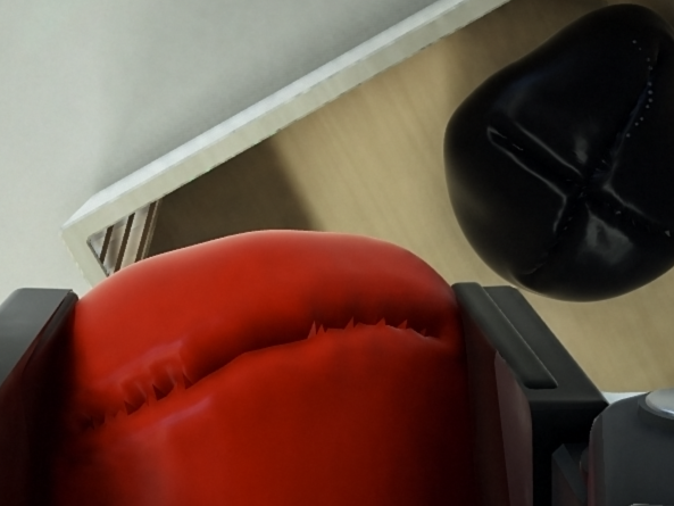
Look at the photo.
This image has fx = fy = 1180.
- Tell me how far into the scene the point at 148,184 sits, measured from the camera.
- Estimated at 21.0 centimetres.
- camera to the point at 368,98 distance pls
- Depth: 27.3 centimetres.
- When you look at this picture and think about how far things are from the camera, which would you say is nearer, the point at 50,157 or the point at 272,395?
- It looks like the point at 272,395 is nearer.
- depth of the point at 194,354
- I'd say 9.7 centimetres.
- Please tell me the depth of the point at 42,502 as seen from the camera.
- Its depth is about 10.0 centimetres.
